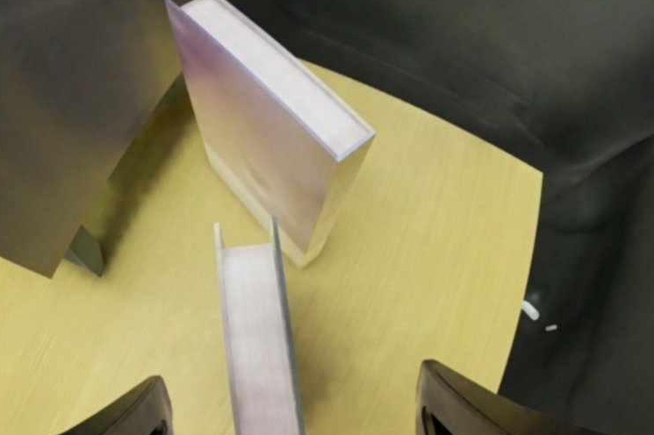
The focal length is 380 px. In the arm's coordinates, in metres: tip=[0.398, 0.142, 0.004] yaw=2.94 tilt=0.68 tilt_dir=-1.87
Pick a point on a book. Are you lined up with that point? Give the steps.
Book: pixel (267, 338)
Going straight down, the gripper lands at: (280, 379)
Offset right in the image ≈ -0.004 m
Offset up in the image ≈ 0.016 m
Image right, in the arm's axes = (cos(yaw), sin(yaw)) = (cos(2.94), sin(2.94)) = (-0.980, 0.200)
Image up, in the arm's axes = (-sin(yaw), cos(yaw)) = (-0.200, -0.980)
Move = offset right × image right + offset up × image up = -0.004 × (-0.980, 0.200) + 0.016 × (-0.200, -0.980) = (0.001, -0.016) m
Target = tip + move = (0.398, 0.142) + (0.001, -0.016) = (0.399, 0.126) m
Distance to move = √(0.001² + (-0.016)²) = 0.016 m
Lined up (within 0.02 m)? 0.016 < 0.02, so yes
